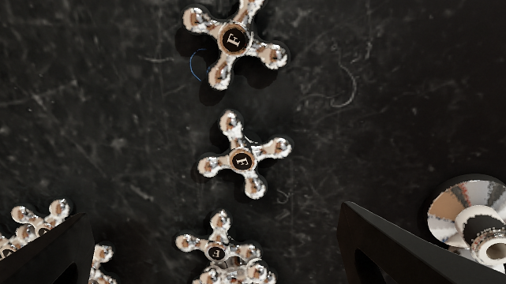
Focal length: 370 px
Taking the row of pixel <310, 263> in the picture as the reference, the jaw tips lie above it.
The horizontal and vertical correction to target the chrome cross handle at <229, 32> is 10 millimeters right and 34 millimeters up.
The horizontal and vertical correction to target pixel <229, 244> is 9 millimeters right and 119 millimeters down.
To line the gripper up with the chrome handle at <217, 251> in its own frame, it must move 122 millimeters down.
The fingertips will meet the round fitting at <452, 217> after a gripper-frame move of 158 millimeters right, 84 millimeters down and 91 millimeters forward.
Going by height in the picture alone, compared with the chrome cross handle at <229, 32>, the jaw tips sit lower.
